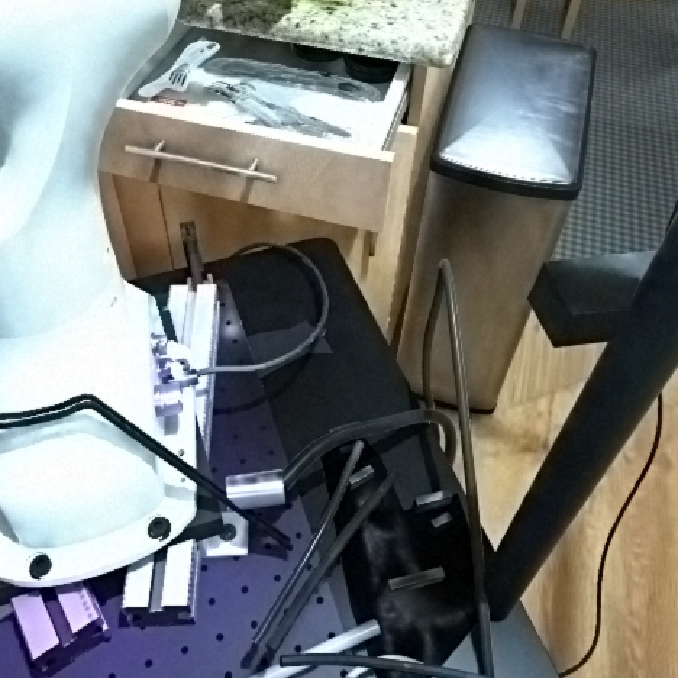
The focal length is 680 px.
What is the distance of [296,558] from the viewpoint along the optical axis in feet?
1.815

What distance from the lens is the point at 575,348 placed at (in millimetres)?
1643

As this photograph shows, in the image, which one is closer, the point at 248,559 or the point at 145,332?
the point at 145,332

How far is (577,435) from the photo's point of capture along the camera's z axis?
347 millimetres

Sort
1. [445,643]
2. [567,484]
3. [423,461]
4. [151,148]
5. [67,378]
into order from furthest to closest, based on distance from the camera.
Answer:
[151,148] > [423,461] > [445,643] > [67,378] > [567,484]

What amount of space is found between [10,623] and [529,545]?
1.218ft

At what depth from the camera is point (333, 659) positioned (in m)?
0.439

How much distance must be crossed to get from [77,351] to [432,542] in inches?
12.52

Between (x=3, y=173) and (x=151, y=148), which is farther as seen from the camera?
(x=151, y=148)

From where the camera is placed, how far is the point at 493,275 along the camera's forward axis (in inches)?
46.54

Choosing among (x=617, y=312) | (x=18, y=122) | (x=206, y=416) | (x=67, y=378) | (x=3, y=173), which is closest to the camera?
(x=617, y=312)

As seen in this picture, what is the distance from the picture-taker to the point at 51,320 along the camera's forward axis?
0.418m

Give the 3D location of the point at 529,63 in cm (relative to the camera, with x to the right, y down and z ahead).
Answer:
(35.4, -51.3, 121.8)

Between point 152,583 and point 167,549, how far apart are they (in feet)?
0.076

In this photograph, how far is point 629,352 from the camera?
292mm

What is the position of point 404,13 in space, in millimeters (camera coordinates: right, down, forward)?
(93, -456, 906)

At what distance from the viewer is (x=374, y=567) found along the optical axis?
1.840 ft

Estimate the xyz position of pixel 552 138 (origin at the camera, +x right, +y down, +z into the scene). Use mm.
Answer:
(345, -326, 1076)

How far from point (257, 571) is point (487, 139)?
781 millimetres

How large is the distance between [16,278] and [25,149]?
82mm

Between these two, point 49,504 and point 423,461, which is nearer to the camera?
point 49,504

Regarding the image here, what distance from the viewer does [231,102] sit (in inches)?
37.77

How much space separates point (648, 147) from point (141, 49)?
2.175 m
